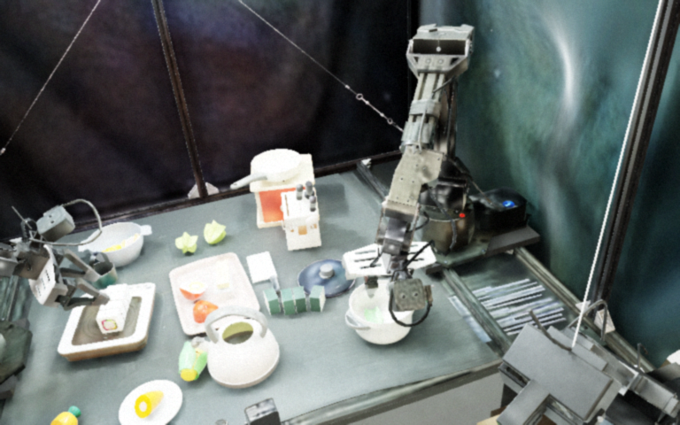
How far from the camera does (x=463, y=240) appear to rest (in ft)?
3.660

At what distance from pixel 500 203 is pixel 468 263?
0.152 meters

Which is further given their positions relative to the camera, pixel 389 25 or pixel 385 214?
pixel 389 25

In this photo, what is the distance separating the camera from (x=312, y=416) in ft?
2.773

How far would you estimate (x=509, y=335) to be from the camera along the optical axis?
0.959 meters

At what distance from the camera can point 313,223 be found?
1.148 m

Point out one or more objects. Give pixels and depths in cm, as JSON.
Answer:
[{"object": "pale toy kettle", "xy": [243, 339], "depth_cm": 98.9}, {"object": "white frying pan", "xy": [266, 171], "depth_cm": 129.8}, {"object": "green sushi slice", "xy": [273, 302], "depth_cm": 102.7}, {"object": "white knife", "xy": [258, 263], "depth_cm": 117.5}]

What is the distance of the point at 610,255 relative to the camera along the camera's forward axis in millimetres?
864

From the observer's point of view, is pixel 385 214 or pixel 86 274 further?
pixel 86 274

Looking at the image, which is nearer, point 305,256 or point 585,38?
point 585,38

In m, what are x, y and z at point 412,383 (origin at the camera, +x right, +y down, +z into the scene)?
(0.118, 0.281, 0.885)

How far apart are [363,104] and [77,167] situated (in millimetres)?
732

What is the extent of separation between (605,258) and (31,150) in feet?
3.970

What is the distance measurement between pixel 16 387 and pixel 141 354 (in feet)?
0.689

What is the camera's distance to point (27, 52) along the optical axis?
3.712 ft

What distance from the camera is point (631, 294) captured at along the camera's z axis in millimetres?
900

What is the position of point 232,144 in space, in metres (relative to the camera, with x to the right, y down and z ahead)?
(-0.276, -0.174, 1.385)

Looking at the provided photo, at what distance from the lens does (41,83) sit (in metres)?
1.169
